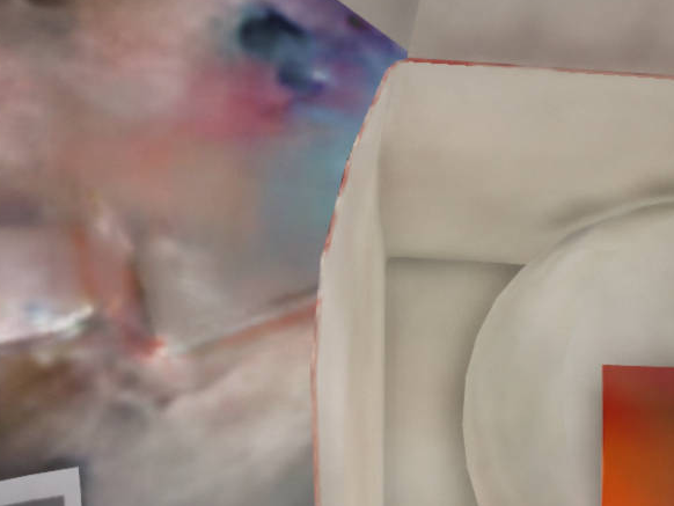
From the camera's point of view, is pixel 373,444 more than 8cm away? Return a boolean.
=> True
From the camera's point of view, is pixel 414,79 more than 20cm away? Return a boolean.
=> False
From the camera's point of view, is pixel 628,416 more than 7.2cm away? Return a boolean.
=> True
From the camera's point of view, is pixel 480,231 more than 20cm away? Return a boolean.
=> False
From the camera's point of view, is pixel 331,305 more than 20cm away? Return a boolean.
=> False
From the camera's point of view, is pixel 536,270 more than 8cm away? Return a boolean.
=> True
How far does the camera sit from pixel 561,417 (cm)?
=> 10.6cm
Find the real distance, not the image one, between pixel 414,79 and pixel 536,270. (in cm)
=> 4.9cm
